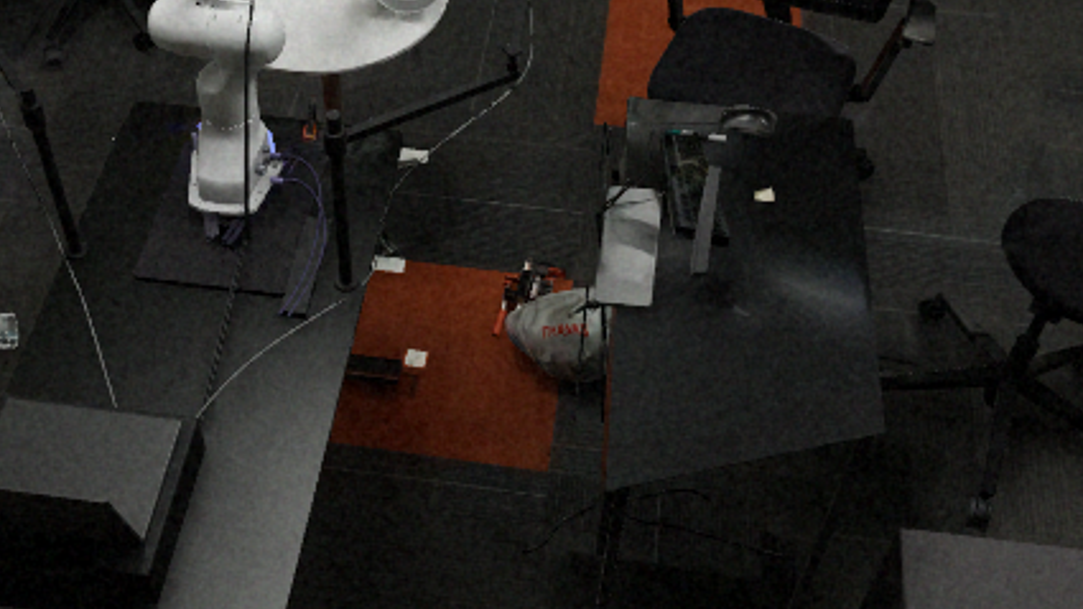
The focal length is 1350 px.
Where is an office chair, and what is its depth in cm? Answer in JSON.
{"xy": [732, 67], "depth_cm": 341.5}
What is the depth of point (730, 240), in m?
2.67
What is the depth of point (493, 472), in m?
3.22
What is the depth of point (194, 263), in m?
2.62
